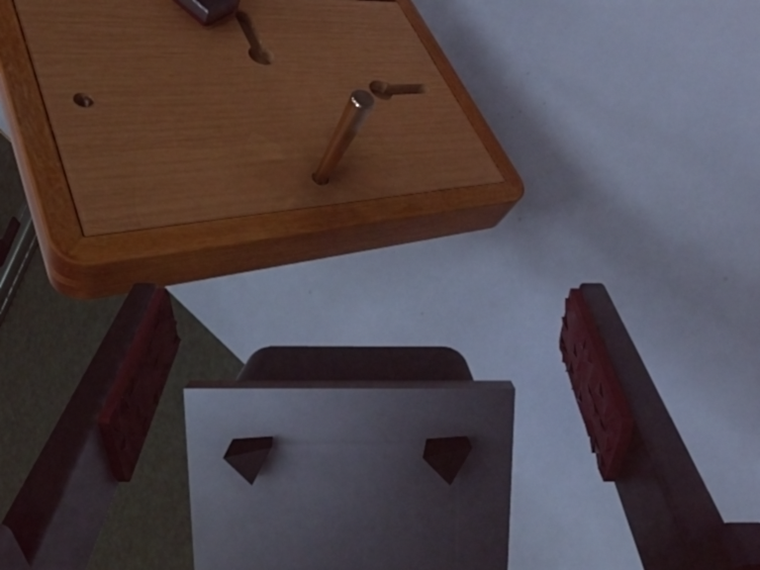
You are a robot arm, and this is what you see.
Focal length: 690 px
**distance from fingertips to the spot at pixel column 276, row 338?**
about 24.4cm

**How far should I advance the hand so its fingertips are level with the spot at pixel column 106, row 237?**
about 4.1cm

**Forward gap along the gripper's axis between gripper tips and the spot at pixel column 601, row 518?**
about 6.1cm

**Need the left-right offset of the spot at pixel column 601, row 518 wrt the fingertips.**
9.8cm right

